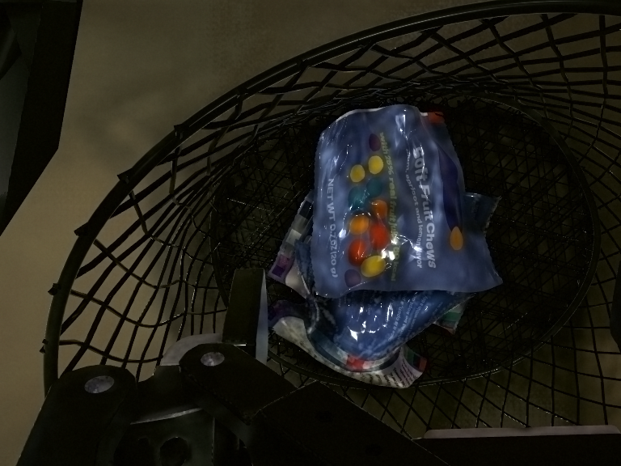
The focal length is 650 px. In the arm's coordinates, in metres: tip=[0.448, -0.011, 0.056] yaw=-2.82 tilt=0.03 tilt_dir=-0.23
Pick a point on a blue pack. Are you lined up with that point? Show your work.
Blue pack: at (392, 157)
Where the gripper would land: (404, 213)
Error right in the picture ≈ -0.003 m
Error up in the picture ≈ 0.018 m
Picture right, in the arm's axes = (cos(yaw), sin(yaw)) = (cos(-2.82), sin(-2.82)) = (-0.949, -0.316)
Picture up, in the arm's axes = (-sin(yaw), cos(yaw)) = (0.316, -0.949)
Move = error right · picture right + error up · picture up = -0.003 · (-0.949, -0.316) + 0.018 · (0.316, -0.949) = (0.009, -0.016) m
Target = tip + move = (0.448, -0.011) + (0.009, -0.016) = (0.457, -0.027) m
Length of the move = √(0.009² + (-0.016)²) = 0.018 m
Lined up (within 0.02 m)? 0.018 < 0.02, so yes
